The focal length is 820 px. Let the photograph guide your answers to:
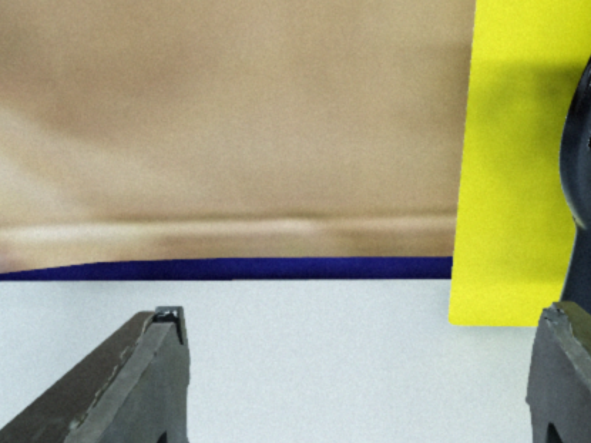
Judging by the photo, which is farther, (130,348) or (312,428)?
(312,428)

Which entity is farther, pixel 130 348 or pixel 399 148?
pixel 399 148

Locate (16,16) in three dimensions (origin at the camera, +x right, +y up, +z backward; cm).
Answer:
(-7.1, 5.3, -21.5)

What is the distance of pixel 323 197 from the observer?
0.899ft

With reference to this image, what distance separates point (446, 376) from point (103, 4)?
0.492 ft

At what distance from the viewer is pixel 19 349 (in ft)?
0.913

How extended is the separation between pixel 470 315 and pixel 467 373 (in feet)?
0.061

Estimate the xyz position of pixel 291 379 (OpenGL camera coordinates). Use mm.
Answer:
(-1, -50, -263)

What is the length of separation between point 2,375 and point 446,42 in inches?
6.91

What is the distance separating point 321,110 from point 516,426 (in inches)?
4.44

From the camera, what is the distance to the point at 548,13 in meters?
0.181

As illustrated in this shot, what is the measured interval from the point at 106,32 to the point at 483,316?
14.4cm

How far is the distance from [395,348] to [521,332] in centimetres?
4.2

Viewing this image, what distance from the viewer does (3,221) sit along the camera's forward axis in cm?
28.5

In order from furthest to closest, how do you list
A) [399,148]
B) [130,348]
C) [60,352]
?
1. [60,352]
2. [399,148]
3. [130,348]

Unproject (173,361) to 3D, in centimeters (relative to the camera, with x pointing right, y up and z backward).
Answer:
(-1.3, -1.5, -9.2)

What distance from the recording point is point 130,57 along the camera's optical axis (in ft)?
0.740

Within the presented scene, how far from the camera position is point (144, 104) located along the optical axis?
0.789ft

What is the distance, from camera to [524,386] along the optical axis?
25.4 centimetres

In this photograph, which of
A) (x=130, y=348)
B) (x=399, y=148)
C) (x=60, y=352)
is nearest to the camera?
(x=130, y=348)

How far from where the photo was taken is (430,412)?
25.2 centimetres

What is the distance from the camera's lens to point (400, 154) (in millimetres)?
254
